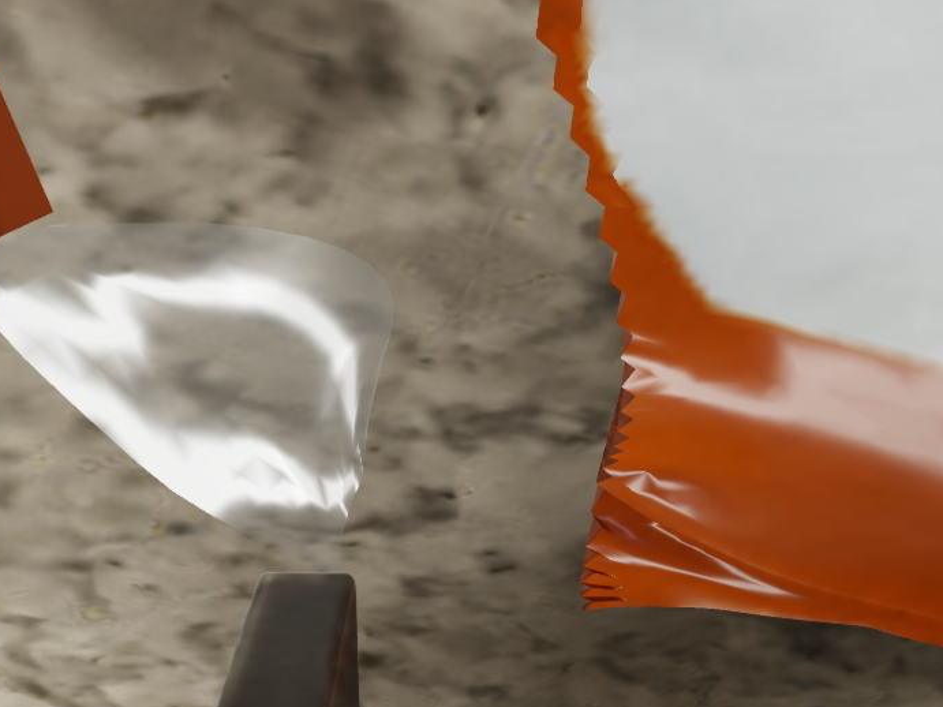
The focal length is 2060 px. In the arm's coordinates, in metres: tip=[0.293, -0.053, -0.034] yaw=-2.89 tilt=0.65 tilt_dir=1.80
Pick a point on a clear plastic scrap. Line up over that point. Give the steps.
Clear plastic scrap: pixel (156, 309)
Where the gripper would land: (887, 546)
Offset right in the picture ≈ -0.064 m
Offset up in the picture ≈ 0.006 m
Picture right, in the arm's axes = (cos(yaw), sin(yaw)) = (cos(-2.89), sin(-2.89)) = (-0.969, -0.249)
Picture up, in the arm's axes = (-sin(yaw), cos(yaw)) = (0.249, -0.969)
Move = offset right * picture right + offset up * picture up = -0.064 * (-0.969, -0.249) + 0.006 * (0.249, -0.969) = (0.064, 0.010) m
New position = tip + move = (0.293, -0.053) + (0.064, 0.010) = (0.357, -0.043) m
Length of the move = sqrt(0.064^2 + 0.010^2) = 0.065 m
Lined up before the move (within 0.02 m)? 0.065 >= 0.02, so no
